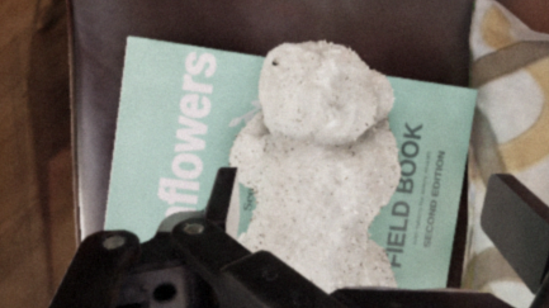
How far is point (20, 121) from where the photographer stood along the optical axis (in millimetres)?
736

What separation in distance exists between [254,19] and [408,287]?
0.221 m

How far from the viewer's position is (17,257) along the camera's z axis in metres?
0.754

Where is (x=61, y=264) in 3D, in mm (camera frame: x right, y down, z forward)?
(-362, 188, 770)

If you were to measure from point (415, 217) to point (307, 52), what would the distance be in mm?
151

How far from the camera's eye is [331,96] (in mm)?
220

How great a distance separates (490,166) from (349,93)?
137 mm

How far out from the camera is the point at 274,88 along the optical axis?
0.824 feet

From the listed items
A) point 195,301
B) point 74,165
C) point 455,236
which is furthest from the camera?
point 455,236

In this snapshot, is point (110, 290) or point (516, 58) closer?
point (110, 290)

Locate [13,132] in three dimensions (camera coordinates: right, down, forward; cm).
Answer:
(-42.6, -3.5, 73.5)

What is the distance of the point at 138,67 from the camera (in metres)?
0.289

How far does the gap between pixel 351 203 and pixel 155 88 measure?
0.475 ft

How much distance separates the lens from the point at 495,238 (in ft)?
0.495

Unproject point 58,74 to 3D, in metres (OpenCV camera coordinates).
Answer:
(-0.355, -0.132, 0.741)

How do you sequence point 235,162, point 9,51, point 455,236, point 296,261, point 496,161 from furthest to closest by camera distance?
point 9,51
point 455,236
point 496,161
point 235,162
point 296,261

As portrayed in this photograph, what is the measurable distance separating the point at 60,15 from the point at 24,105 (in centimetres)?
15.8

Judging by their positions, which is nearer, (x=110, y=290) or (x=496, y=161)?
(x=110, y=290)

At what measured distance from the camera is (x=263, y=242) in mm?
248

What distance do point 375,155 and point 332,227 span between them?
0.049 meters

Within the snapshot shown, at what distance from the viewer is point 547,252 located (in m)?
0.123

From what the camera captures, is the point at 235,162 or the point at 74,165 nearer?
the point at 235,162

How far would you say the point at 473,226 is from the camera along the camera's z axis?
0.324 m
